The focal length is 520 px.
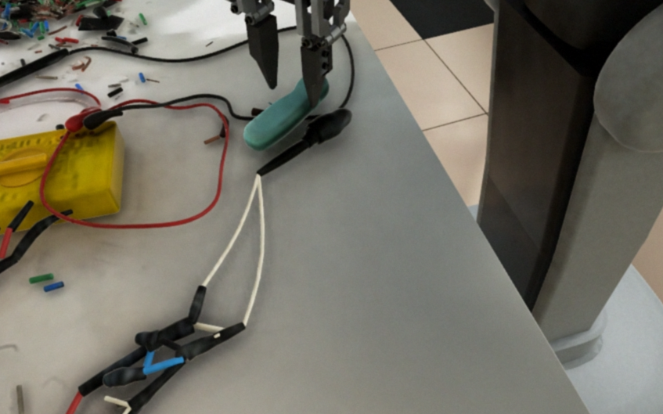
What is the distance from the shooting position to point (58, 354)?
0.302 m

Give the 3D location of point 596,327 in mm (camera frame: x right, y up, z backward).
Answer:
(442, -201, -878)

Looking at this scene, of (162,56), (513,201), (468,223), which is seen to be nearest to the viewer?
(468,223)

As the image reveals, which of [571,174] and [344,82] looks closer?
[344,82]

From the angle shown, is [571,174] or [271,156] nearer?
[271,156]

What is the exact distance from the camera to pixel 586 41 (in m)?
0.445

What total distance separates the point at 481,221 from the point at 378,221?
1.740 feet

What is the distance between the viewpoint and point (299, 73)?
467 mm

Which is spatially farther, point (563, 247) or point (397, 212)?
point (563, 247)

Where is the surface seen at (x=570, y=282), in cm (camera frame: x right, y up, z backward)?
(31.6, -10.0, -69.5)

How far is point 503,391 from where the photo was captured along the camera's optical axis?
28.6cm

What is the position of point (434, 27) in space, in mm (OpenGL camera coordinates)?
(405, 710, -2051)

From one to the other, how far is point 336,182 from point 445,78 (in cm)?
158.0

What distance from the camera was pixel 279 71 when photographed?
47.0 cm

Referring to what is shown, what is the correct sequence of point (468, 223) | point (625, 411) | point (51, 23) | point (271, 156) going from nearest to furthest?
point (468, 223) < point (271, 156) < point (51, 23) < point (625, 411)

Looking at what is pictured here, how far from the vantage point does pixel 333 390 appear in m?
0.287

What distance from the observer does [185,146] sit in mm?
410

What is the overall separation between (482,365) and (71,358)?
0.237 metres

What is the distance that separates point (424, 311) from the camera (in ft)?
1.039

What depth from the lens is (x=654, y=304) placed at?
99.9cm

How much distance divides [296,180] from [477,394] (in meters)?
0.190

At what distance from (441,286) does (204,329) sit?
147mm

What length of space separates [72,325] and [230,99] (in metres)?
0.223
